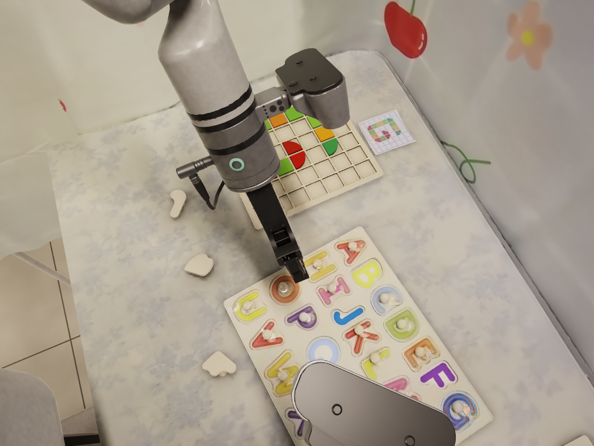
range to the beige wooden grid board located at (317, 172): 0.672 metres
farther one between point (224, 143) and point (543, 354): point (543, 354)
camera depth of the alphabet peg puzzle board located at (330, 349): 0.562 metres
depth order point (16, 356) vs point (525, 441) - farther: point (16, 356)
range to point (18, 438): 0.291 metres
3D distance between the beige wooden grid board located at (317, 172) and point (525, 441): 0.450 metres
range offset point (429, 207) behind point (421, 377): 0.104 metres
